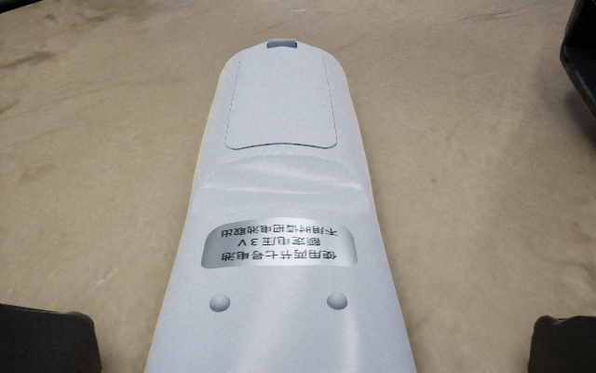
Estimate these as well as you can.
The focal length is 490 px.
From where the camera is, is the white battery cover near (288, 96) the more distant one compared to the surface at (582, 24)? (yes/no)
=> no
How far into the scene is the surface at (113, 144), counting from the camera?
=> about 15.7 cm
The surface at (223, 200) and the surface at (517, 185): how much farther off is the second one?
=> about 3.2 cm
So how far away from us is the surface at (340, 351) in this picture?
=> about 7.2 cm
